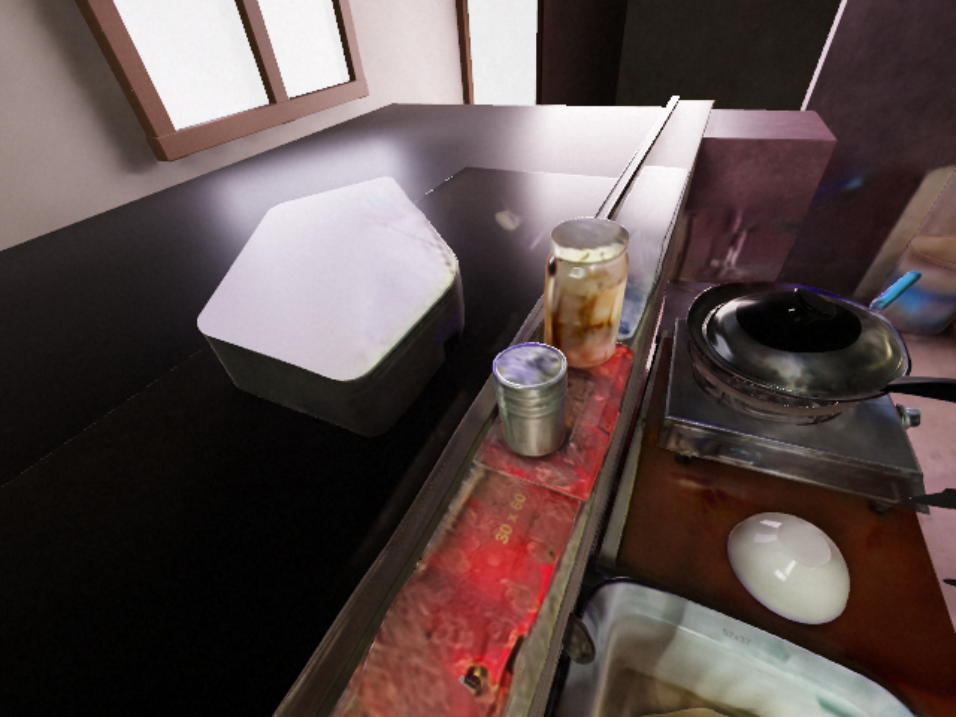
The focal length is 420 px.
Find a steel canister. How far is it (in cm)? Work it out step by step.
Pixel: (526, 404)
Edges: (530, 343), (530, 455)
Apparent size = 455 − 343 = 112 px
Physical size ≈ 8.6 cm
Depth = focal length × physical size / apparent size = 420 × 8.6 / 112 = 32.2 cm
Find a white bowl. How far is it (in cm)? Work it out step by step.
Pixel: (778, 577)
Edges: (757, 600), (824, 533)
Apparent size = √((824 − 757)² + (600 − 533)²) = 95 px
Physical size ≈ 12.7 cm
Depth = focal length × physical size / apparent size = 420 × 12.7 / 95 = 56.1 cm
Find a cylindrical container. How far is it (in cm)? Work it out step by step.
Pixel: (587, 339)
Edges: (543, 308), (621, 309)
Apparent size = √((621 − 543)² + (309 − 308)²) = 78 px
Physical size ≈ 6.7 cm
Depth = focal length × physical size / apparent size = 420 × 6.7 / 78 = 36.1 cm
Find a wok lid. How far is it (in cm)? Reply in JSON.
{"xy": [759, 345], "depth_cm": 64.9}
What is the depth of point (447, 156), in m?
1.03
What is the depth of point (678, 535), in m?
0.65
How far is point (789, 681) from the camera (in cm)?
48.8
